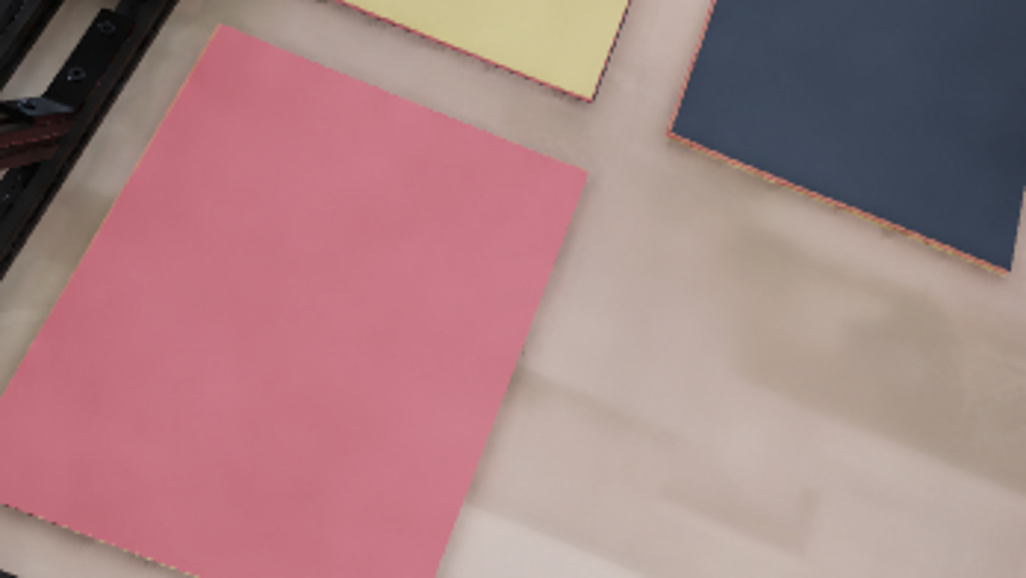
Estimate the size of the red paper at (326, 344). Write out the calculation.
Actual size ≈ 22.9 cm
Endpoints: (85, 253), (498, 410)
Size in the image = √((498 − 85)² + (410 − 253)²) = 442 px
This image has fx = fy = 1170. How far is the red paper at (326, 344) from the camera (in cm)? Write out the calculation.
Depth = focal length × actual size ÷ size in the image = 1170 × 22.9 ÷ 442 = 60.6 cm
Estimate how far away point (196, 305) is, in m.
0.61
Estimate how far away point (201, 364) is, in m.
0.60
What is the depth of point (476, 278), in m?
0.65
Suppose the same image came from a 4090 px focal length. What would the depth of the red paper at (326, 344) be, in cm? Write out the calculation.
Depth = focal length × actual size ÷ size in the image = 4090 × 22.9 ÷ 442 = 211.9 cm
